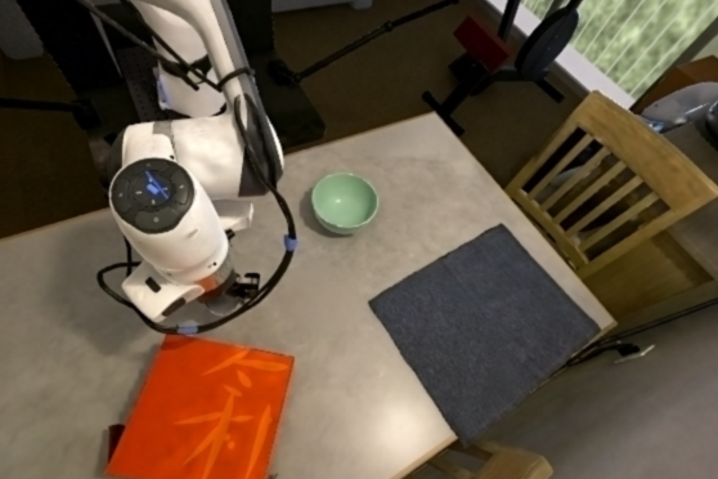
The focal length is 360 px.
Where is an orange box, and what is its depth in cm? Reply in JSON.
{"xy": [192, 394], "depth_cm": 54.8}
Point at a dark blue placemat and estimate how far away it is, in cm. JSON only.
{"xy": [476, 368], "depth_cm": 73.0}
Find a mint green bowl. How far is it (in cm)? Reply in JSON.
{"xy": [350, 204], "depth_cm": 88.1}
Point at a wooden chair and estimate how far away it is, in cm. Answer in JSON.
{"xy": [505, 478], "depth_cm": 54.9}
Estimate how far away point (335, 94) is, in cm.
222.1
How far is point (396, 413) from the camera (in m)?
0.670
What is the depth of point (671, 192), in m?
0.968
